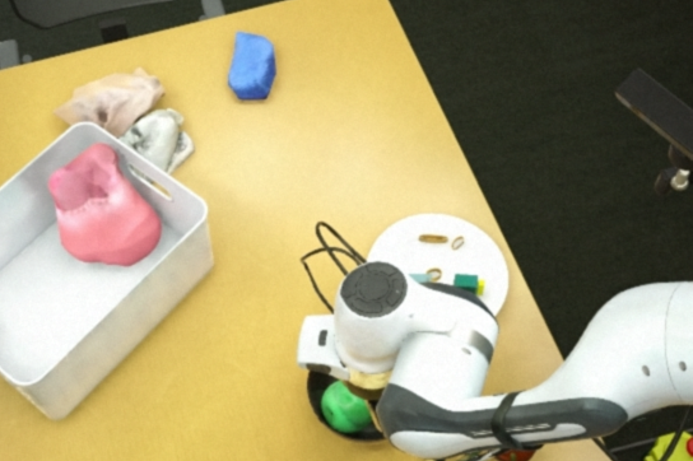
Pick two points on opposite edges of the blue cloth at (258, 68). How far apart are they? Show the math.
Real size ≈ 8.6 cm
Edge pixels: (231, 63), (276, 72)
Size in the image = sqrt((276 - 231)^2 + (72 - 63)^2) = 46 px
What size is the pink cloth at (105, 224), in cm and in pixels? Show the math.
Real size ≈ 19.5 cm
Edge pixels: (66, 164), (132, 264)
Size in the image = sqrt((132 - 66)^2 + (264 - 164)^2) = 120 px
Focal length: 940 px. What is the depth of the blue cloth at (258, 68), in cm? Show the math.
Distance = focal length * real size / size in the image = 940 * 8.6 / 46 = 175.7 cm
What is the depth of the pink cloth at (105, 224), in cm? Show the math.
Distance = focal length * real size / size in the image = 940 * 19.5 / 120 = 152.8 cm
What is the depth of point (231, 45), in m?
1.799
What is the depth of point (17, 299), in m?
1.530
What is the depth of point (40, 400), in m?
1.344
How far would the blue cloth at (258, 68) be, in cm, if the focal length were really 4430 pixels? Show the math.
Distance = focal length * real size / size in the image = 4430 * 8.6 / 46 = 828.2 cm
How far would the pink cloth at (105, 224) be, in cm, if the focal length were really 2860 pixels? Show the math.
Distance = focal length * real size / size in the image = 2860 * 19.5 / 120 = 464.8 cm
